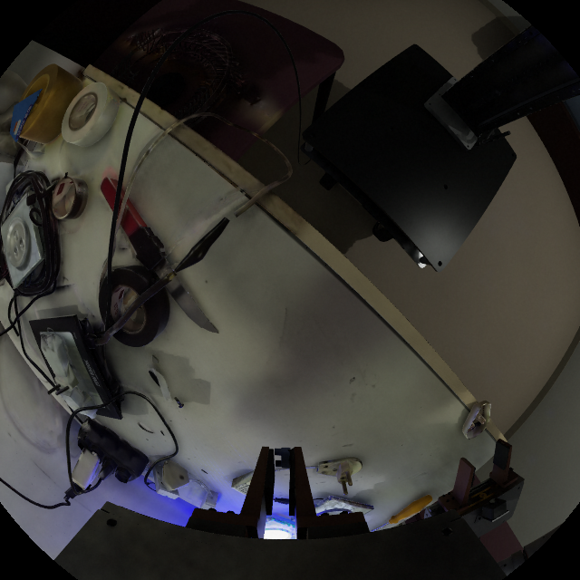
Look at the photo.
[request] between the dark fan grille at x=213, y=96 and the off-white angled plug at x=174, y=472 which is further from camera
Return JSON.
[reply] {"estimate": "dark fan grille"}
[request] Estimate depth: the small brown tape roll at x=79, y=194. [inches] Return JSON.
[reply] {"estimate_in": 6.1}
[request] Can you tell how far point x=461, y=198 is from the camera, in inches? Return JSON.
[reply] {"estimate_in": 19.6}
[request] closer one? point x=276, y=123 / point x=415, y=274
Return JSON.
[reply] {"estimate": "point x=276, y=123"}
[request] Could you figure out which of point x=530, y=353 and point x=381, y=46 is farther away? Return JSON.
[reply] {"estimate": "point x=530, y=353"}
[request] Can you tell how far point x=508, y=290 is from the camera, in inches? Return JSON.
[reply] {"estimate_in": 37.2}
